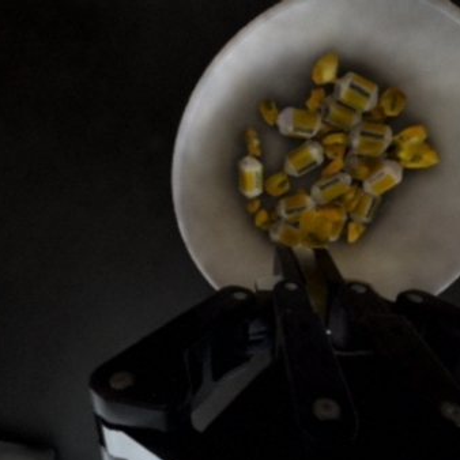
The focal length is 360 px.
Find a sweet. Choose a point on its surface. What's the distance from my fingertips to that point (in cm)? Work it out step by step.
Where the fingertips would meet: at (299, 265), depth ≈ 16.9 cm
Sweet: at (379, 177), depth ≈ 21.3 cm
Ahead = object depth - fingertip depth = 21.3 - 16.9 = 4.4 cm
Right of the fingertips ≈ 5.4 cm
Down from the fingertips ≈ -5.2 cm
Distance = sqrt(ahead^2 + right^2 + down^2) = sqrt(4.4^2 + 5.4^2 + (-5.2)^2) = 8.7 cm
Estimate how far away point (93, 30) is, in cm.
20.0
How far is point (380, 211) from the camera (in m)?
0.24
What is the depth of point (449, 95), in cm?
17.3
